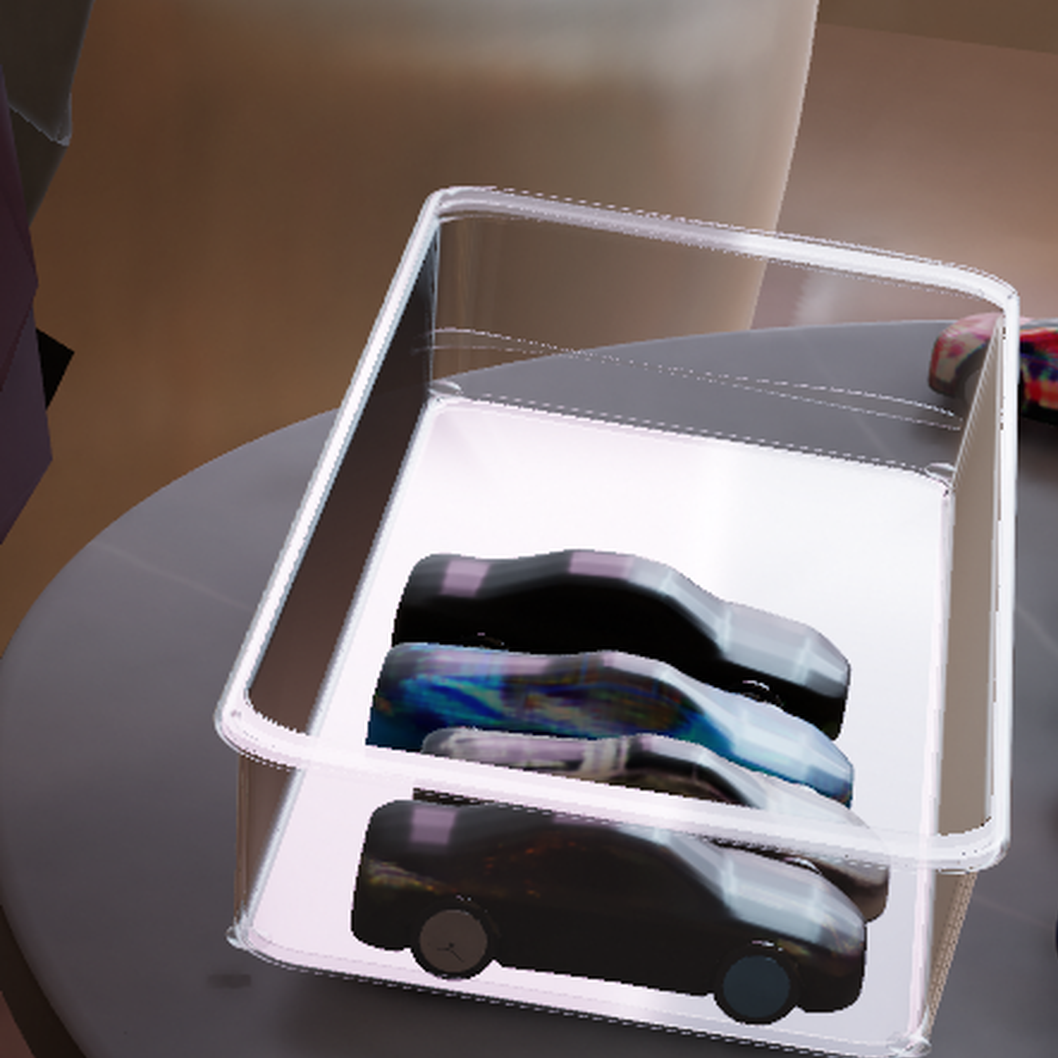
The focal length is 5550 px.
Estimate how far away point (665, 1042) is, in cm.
72.2
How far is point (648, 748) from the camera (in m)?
0.758
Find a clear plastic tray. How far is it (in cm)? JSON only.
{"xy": [849, 500], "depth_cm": 93.9}
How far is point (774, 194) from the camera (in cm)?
212.6
